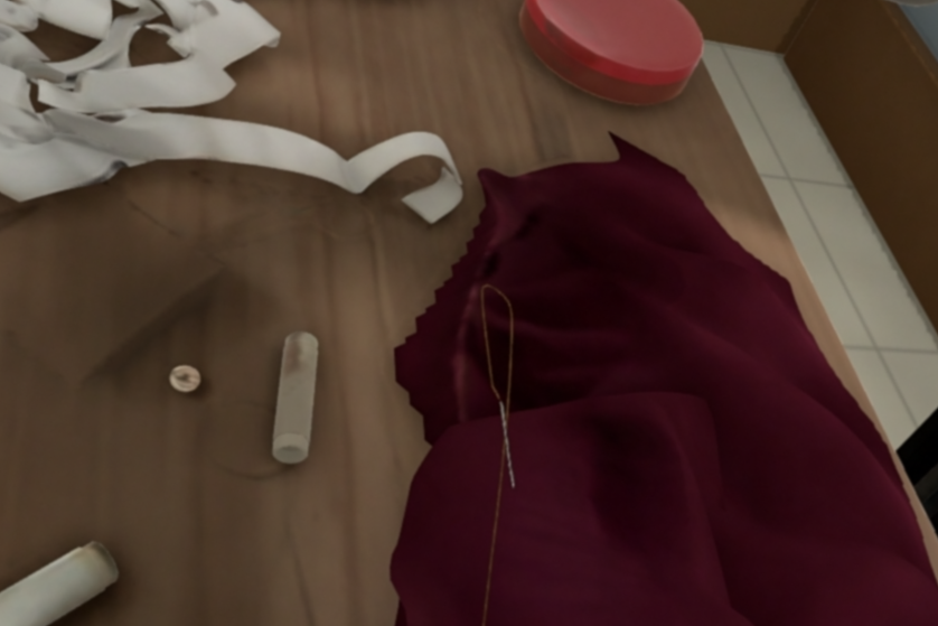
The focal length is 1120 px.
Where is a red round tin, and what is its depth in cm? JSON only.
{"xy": [600, 82], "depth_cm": 63.0}
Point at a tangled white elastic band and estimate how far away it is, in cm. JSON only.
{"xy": [25, 145], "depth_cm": 44.1}
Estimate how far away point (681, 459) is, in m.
0.406
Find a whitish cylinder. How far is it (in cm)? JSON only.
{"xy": [300, 361], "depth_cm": 42.3}
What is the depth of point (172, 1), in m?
0.525
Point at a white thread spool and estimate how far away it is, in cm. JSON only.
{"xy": [76, 580], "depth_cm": 33.8}
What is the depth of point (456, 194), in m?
0.527
